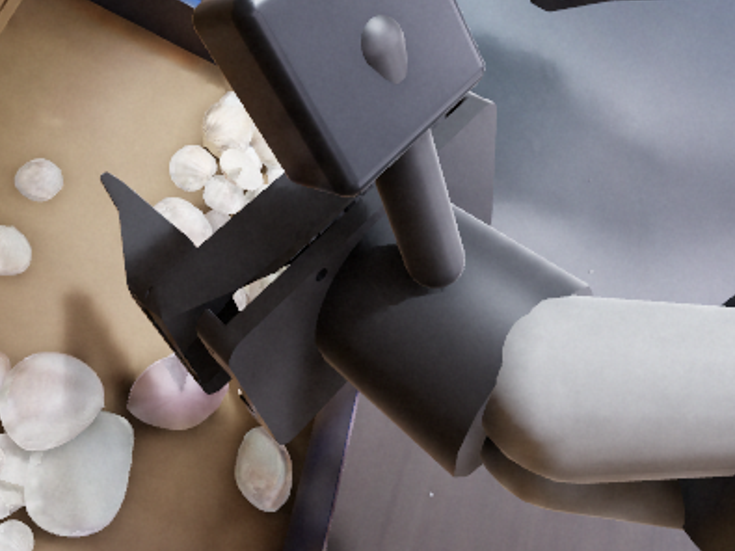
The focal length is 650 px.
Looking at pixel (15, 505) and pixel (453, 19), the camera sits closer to pixel (453, 19).
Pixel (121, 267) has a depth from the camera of 28.5 centimetres.
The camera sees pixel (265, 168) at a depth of 33.0 centimetres.
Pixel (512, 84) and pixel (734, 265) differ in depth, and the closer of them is pixel (512, 84).
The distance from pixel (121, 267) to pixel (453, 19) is 21.5 centimetres.
